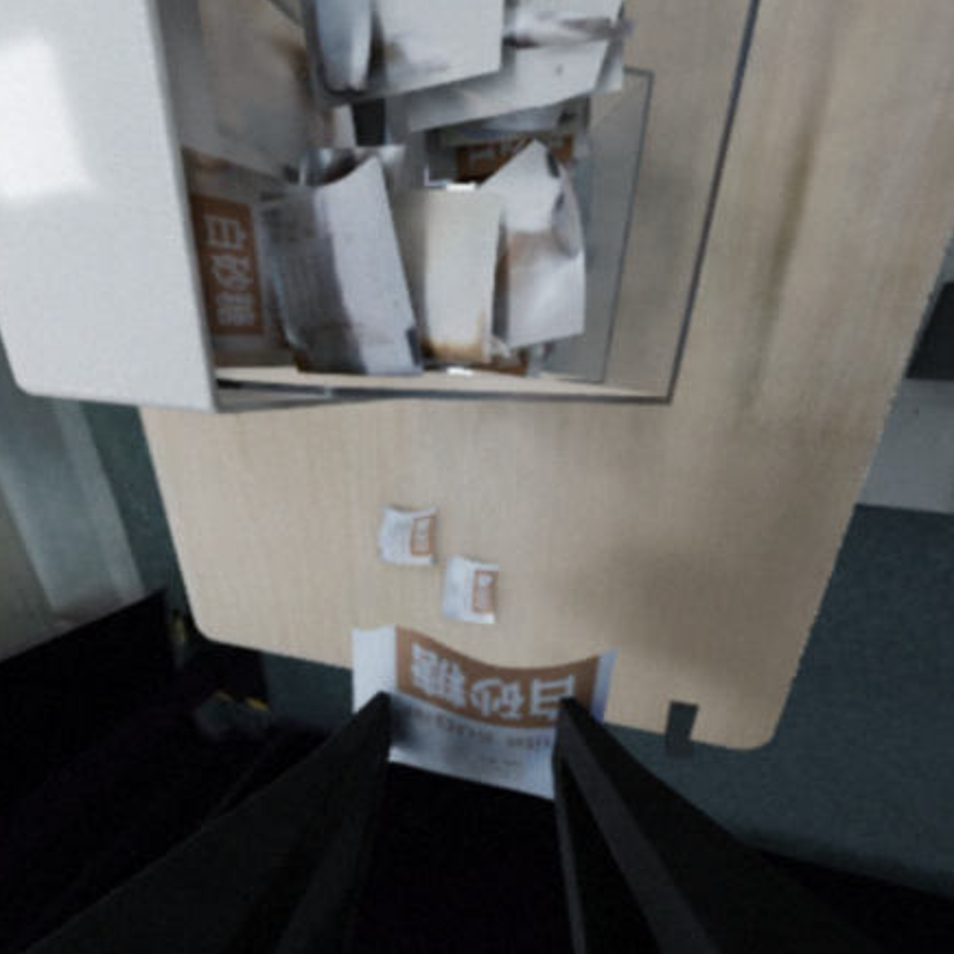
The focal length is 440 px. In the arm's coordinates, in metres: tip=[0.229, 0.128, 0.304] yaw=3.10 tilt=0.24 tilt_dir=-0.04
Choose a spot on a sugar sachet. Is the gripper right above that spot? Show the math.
Sugar sachet: at (545, 224)
Going straight down, the gripper lands at: (557, 475)
Gap right in the picture ≈ -0.002 m
Gap up in the picture ≈ 0.117 m
Picture right, in the arm's axes = (cos(yaw), sin(yaw)) = (cos(3.10), sin(3.10)) = (-0.999, 0.042)
Picture up, in the arm's axes = (-sin(yaw), cos(yaw)) = (-0.042, -0.999)
Move = gap right * picture right + gap up * picture up = -0.002 * (-0.999, 0.042) + 0.117 * (-0.042, -0.999) = (-0.003, -0.117) m
Goal = tip + move = (0.229, 0.128) + (-0.003, -0.117) = (0.226, 0.011) m
Length of the move = sqrt((-0.003)^2 + (-0.117)^2) = 0.117 m
Lined up (within 0.02 m)? 0.117 >= 0.02, so no
